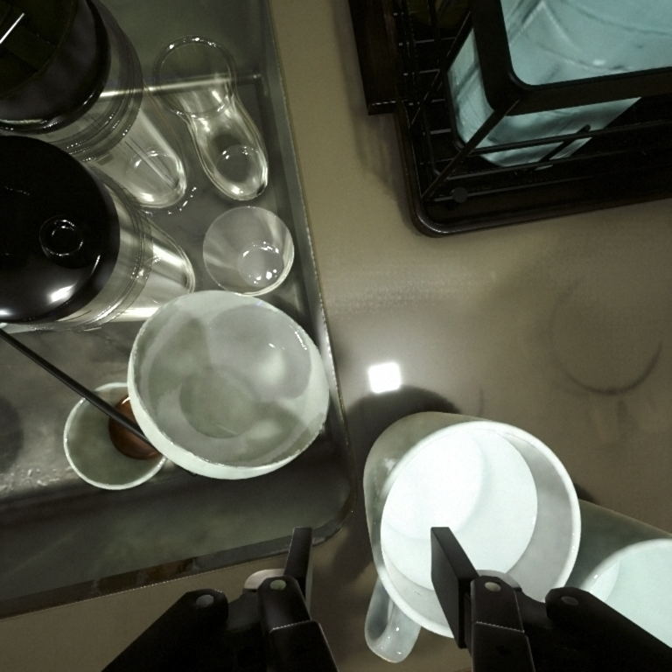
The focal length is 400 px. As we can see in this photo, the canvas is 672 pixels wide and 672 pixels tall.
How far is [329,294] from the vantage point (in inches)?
9.12

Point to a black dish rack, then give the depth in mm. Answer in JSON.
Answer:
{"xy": [633, 175], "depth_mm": 246}

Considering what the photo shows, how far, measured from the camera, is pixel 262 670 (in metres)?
0.104

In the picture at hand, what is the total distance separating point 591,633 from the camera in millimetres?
94

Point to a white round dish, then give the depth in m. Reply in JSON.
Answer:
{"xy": [207, 397], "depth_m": 0.358}

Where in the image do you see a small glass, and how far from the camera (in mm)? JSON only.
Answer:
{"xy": [248, 243], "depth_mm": 395}

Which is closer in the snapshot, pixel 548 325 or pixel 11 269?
pixel 11 269

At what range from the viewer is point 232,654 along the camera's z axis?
0.102 m

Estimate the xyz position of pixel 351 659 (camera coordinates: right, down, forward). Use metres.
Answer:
(0.009, 0.188, 0.231)

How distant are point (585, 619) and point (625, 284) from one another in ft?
0.717

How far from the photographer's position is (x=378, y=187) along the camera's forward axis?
0.235 m

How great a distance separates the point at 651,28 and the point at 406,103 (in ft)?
0.385

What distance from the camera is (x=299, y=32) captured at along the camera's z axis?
0.759 feet

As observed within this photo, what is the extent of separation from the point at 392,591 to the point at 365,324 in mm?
132

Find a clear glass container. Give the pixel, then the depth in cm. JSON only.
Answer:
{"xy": [234, 143], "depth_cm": 30.1}

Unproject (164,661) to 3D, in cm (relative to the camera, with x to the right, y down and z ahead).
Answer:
(-3.7, 7.0, 8.5)

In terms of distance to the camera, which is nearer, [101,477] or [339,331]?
[339,331]

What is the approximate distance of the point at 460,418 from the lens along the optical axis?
176 millimetres

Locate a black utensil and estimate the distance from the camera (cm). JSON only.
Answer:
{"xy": [87, 393], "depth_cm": 32.4}

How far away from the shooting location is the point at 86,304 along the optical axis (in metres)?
0.216

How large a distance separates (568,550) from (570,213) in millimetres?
175

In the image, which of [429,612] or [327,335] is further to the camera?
[327,335]
